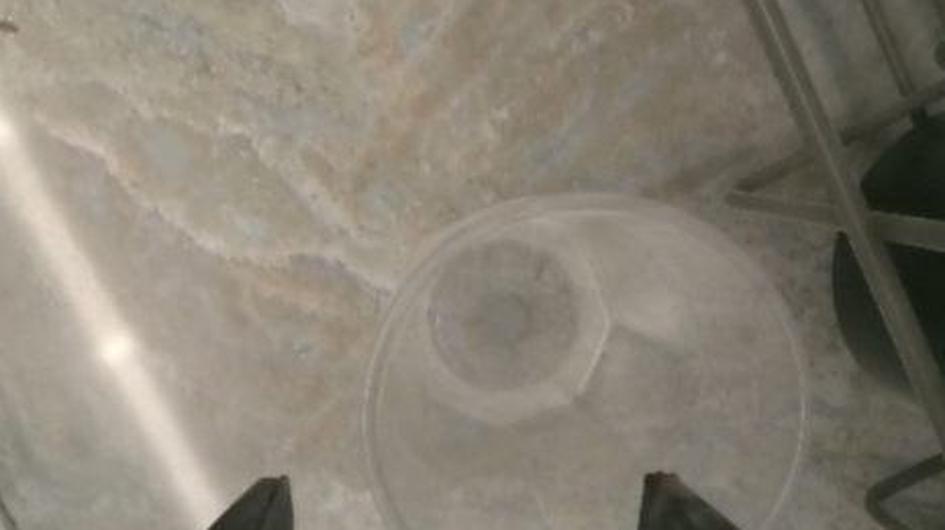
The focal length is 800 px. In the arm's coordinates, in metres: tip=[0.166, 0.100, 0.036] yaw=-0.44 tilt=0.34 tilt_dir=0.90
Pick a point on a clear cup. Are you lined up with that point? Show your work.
Clear cup: pixel (507, 347)
Going straight down, the gripper lands at: (408, 311)
Gap right in the image ≈ 0.028 m
Gap up in the image ≈ -0.013 m
Image right, in the arm's axes = (cos(yaw), sin(yaw)) = (cos(-0.44), sin(-0.44)) = (0.905, -0.426)
Image up, in the arm's axes = (-sin(yaw), cos(yaw)) = (0.426, 0.905)
Move = gap right × image right + gap up × image up = 0.028 × (0.905, -0.426) + (-0.013) × (0.426, 0.905) = (0.020, -0.024) m
New position = tip + move = (0.166, 0.100) + (0.020, -0.024) = (0.186, 0.076) m
Length of the move = √(0.020² + (-0.024)²) = 0.031 m
Lined up (within 0.02 m)? 0.031 ≥ 0.02, so no
